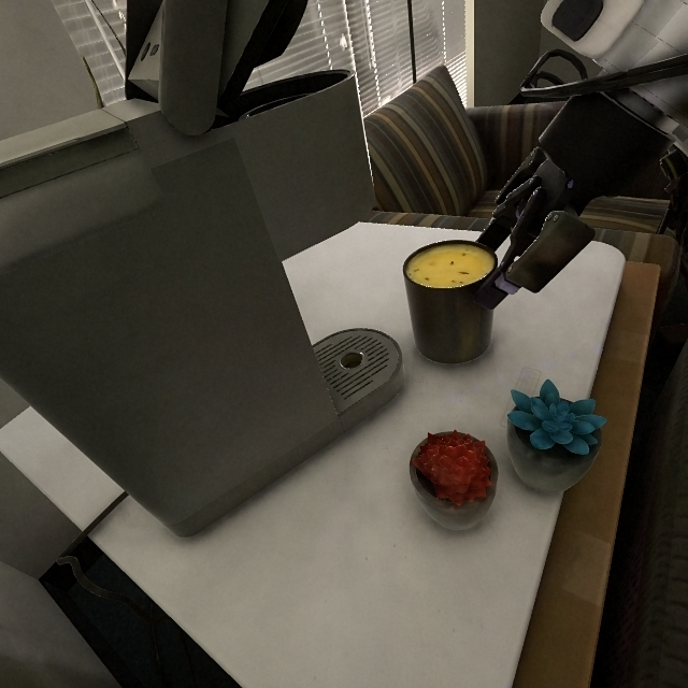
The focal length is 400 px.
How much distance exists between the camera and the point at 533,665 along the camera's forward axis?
269 millimetres

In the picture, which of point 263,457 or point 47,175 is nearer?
point 47,175

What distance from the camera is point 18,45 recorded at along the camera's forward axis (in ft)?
2.397

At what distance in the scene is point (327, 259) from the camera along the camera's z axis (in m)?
0.654

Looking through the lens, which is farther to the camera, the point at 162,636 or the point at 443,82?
the point at 443,82

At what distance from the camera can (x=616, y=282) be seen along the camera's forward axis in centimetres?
46.8

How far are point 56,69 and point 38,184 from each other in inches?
34.29

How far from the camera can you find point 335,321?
52.6 centimetres

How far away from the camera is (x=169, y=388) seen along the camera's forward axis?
0.262 meters

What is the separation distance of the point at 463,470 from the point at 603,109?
0.250 metres

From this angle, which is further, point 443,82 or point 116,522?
point 443,82

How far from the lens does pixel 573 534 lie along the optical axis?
321mm

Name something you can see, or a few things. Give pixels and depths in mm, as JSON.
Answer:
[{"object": "candle", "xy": [459, 266], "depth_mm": 393}, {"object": "power cord", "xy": [149, 617], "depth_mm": 392}, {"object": "grey machine", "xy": [147, 253], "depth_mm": 217}, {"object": "red succulent", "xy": [463, 482], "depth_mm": 263}, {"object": "blue succulent", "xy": [554, 457], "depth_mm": 277}]

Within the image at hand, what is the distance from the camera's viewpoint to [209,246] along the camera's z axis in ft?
0.763

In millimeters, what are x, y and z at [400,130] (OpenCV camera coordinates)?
(136, -515, 971)

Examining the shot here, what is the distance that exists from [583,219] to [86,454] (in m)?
1.152

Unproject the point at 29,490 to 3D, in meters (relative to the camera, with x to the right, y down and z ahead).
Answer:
(-0.717, 0.335, 0.917)

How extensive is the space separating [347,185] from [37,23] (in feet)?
2.929
